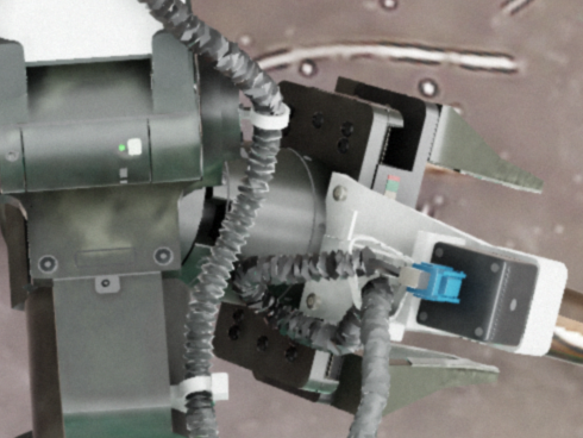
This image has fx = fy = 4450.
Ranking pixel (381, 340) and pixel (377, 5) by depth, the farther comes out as pixel (377, 5).
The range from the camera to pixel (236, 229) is 1.5 meters.
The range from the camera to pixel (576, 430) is 1.7 meters.
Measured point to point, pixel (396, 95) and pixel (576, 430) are 0.2 meters apart.
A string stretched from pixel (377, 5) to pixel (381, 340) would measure 0.3 meters.
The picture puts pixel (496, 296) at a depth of 1.5 meters.
